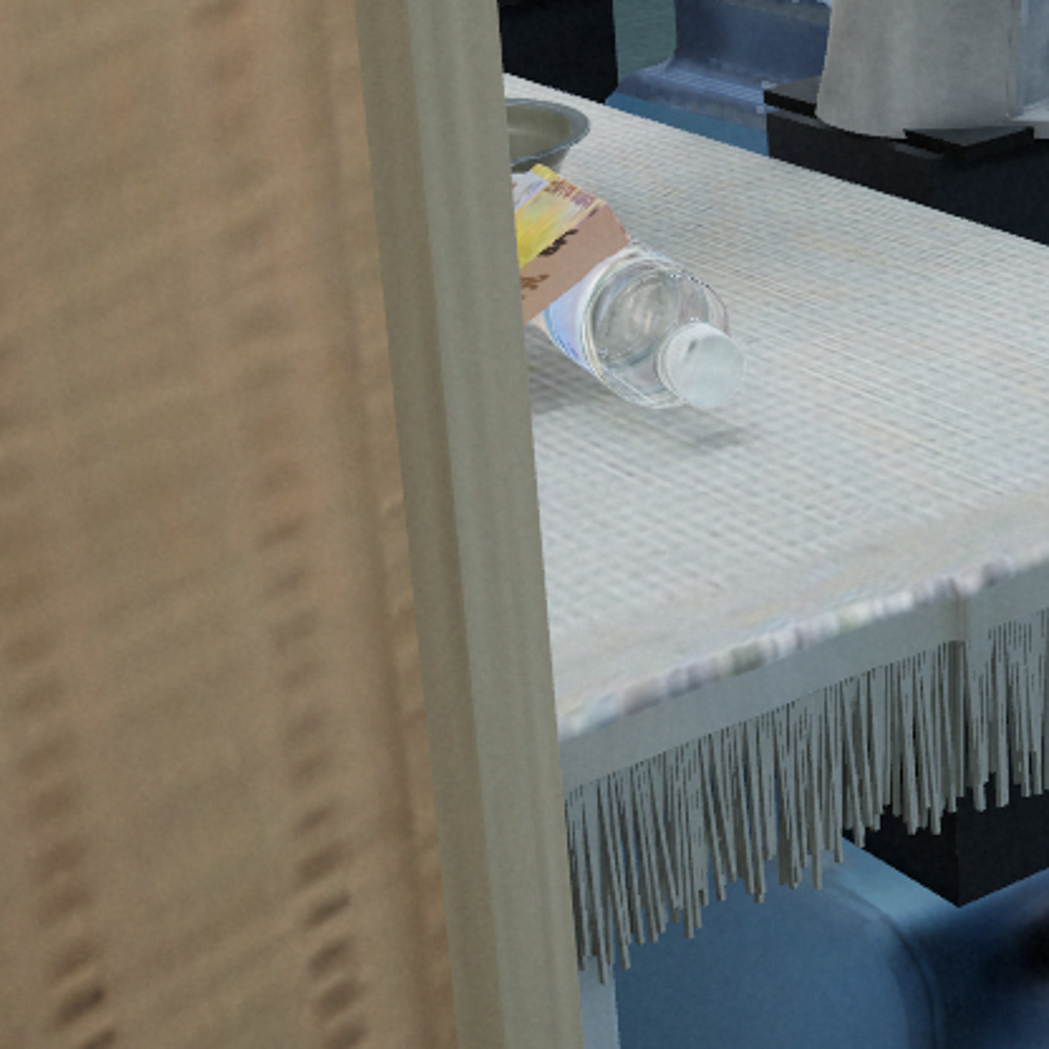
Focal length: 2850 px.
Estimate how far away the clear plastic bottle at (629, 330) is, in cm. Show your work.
Physical size ≈ 5.6 cm
Endpoints: (595, 377), (680, 264)
Apparent size = √((680 - 595)² + (377 - 264)²) = 141 px
Depth = focal length · physical size / apparent size = 2850 · 5.6 / 141 = 113.2 cm
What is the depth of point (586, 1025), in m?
1.112
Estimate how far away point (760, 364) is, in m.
1.182
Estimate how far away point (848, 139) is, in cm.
150.7
